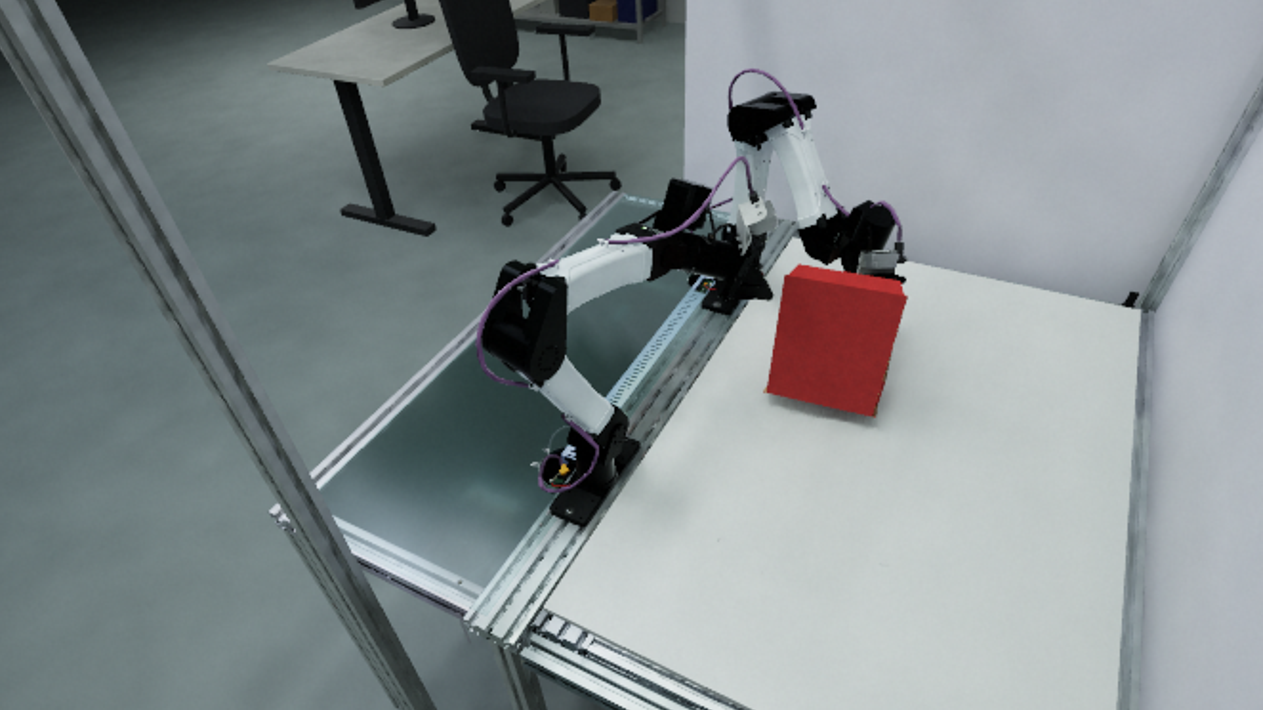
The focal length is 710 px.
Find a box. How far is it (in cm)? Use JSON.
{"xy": [853, 352], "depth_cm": 115.0}
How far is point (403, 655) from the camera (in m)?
1.254
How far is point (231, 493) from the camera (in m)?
2.271
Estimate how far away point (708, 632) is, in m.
0.984
